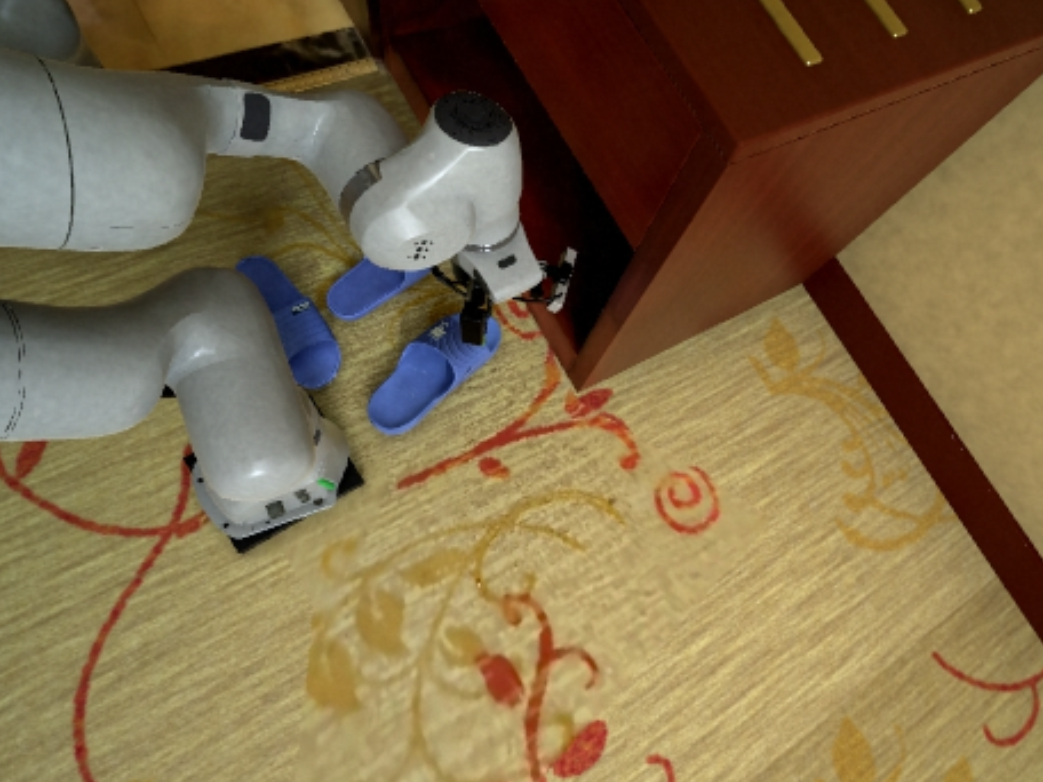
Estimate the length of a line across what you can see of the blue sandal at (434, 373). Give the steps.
True size: about 10.6 cm
Endpoints: (409, 345), (450, 391)
Size in the image = sqrt((450 - 409)^2 + (391 - 345)^2) = 62 px
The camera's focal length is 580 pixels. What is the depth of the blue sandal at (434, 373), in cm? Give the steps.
Distance from the camera = focal length * true size / size in the image = 580 * 10.6 / 62 = 99.2 cm
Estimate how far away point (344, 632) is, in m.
0.888
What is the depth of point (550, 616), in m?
0.960
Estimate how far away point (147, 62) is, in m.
1.083
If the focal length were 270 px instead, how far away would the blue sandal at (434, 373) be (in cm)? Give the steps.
Distance from the camera = focal length * true size / size in the image = 270 * 10.6 / 62 = 46.2 cm
